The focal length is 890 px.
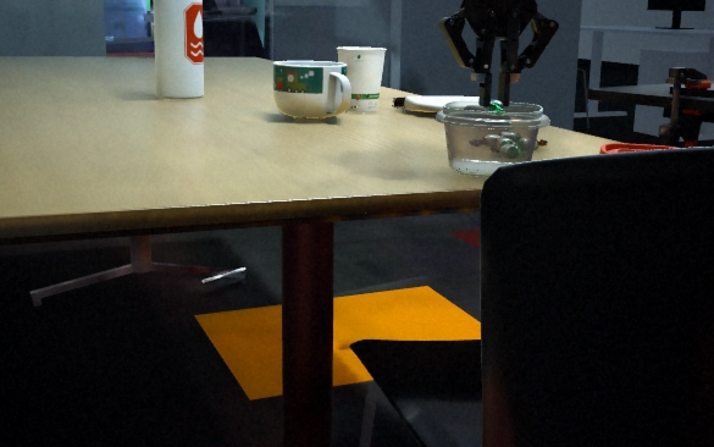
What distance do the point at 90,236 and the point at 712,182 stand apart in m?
0.53

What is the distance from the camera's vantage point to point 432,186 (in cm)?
93.0

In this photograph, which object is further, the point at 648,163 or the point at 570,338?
the point at 570,338

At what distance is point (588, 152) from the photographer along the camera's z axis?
1.18 m

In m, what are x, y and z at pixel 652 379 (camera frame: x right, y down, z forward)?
(0.253, 0.133, 0.759)

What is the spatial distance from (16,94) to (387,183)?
101.7cm

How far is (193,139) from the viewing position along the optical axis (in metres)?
1.19

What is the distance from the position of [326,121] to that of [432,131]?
0.596 feet

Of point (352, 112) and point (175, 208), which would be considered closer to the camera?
point (175, 208)

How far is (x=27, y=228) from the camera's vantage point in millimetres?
760

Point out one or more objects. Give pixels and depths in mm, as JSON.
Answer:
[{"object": "mug", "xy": [319, 88], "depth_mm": 1384}, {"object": "white bottle", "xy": [176, 79], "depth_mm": 1651}]

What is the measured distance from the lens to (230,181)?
0.93 meters

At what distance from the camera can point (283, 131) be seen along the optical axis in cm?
129.4

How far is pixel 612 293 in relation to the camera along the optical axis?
73.8cm

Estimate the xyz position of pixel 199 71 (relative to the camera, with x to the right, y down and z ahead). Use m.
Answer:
(-0.298, -0.287, 1.673)

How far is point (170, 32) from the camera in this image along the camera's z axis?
1.63 metres

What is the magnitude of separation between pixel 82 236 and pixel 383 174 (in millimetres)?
346
